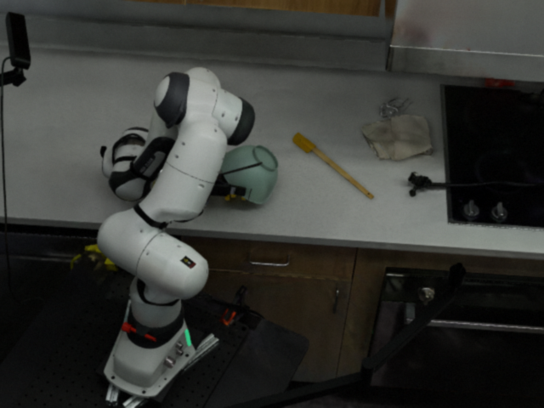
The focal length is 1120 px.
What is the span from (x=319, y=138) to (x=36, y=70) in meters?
0.822

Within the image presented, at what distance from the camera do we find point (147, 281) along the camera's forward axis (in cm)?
230.7

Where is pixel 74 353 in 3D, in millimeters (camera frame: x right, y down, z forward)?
(-461, 348, 2618)

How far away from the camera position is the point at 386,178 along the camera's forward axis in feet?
9.714

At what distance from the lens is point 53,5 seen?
311.9 centimetres

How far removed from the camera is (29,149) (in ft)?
9.758

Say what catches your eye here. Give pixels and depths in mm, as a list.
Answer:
- spatula (306, 147): 3008 mm
- beige folded cloth (407, 140): 3020 mm

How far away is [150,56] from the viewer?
10.512ft

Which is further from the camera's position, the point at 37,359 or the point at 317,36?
the point at 317,36

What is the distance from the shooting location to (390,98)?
314.0cm

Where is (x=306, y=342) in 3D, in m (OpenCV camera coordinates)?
(0.082, 0.331, 2.674)

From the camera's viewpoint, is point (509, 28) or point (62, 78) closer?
point (509, 28)

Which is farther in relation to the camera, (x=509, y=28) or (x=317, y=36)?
(x=317, y=36)

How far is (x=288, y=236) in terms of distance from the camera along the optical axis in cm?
283.5

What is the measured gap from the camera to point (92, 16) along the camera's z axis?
123.73 inches

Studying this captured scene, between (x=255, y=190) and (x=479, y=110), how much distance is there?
28.67 inches

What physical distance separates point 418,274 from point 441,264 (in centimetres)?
6.5

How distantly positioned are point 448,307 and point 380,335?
23.5 cm
